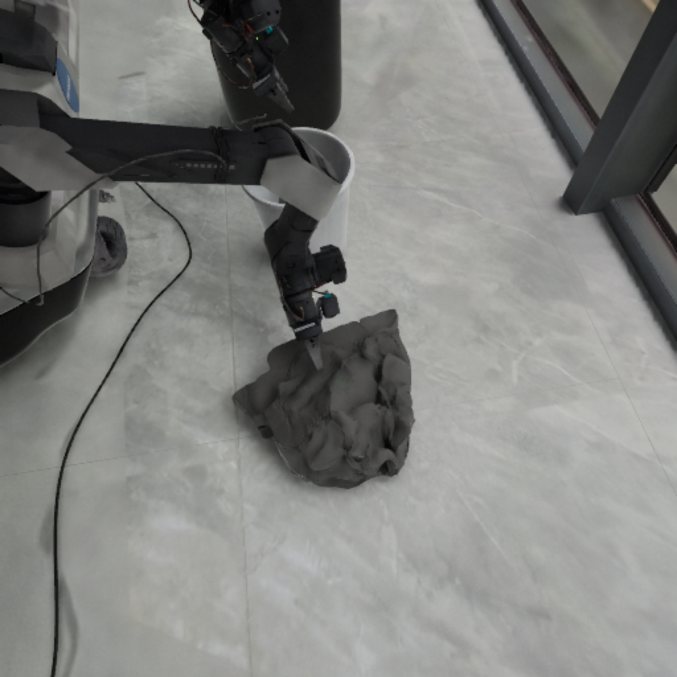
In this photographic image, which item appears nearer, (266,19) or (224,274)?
(266,19)

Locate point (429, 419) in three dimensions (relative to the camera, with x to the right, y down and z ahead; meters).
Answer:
(0.175, 0.157, 0.961)

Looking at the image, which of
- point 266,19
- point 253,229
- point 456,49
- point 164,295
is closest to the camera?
point 266,19

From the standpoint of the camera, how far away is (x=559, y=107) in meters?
1.35

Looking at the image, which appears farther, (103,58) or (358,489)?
(103,58)

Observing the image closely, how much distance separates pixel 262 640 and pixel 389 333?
0.56m

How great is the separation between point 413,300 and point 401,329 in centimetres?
8.1

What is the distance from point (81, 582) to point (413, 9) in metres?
1.89

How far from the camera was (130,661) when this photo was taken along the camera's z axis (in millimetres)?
779

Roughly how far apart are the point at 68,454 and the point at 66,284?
1.060ft

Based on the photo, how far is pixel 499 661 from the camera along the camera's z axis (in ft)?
2.50

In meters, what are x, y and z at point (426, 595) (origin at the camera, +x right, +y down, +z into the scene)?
(0.144, 0.420, 0.810)

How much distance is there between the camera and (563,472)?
901 mm

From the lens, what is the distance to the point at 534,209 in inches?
48.15

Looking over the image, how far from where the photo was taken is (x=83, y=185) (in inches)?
21.57

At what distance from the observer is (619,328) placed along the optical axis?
1049 mm

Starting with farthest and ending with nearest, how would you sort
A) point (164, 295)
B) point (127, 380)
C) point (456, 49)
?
point (456, 49) > point (164, 295) > point (127, 380)

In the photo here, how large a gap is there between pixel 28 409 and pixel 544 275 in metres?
1.13

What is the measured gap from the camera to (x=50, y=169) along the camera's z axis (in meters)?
0.52

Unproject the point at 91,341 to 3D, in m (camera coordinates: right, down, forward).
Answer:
(-0.535, 0.007, 1.076)

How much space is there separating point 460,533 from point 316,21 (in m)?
1.11

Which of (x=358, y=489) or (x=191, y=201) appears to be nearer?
(x=358, y=489)

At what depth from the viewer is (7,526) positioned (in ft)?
2.91
